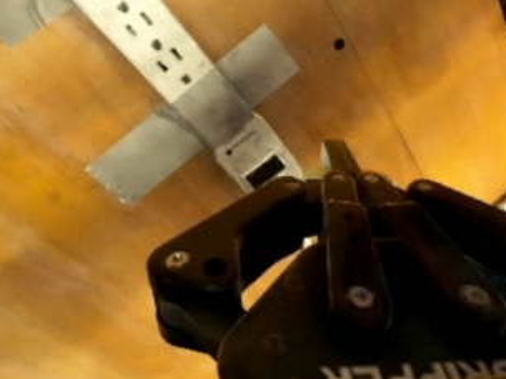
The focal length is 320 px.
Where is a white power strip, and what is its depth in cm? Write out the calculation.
Position in the image: (140, 42)
Endpoints: (119, 49), (167, 9)
Size in pixels = √((167 − 119)² + (49 − 9)²) = 62 px
Physical size ≈ 4.1 cm
Depth = focal length × physical size / size in pixels = 320 × 4.1 / 62 = 21.2 cm
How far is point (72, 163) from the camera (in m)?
0.26
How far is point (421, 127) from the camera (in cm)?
32.7
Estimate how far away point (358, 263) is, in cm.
7.6
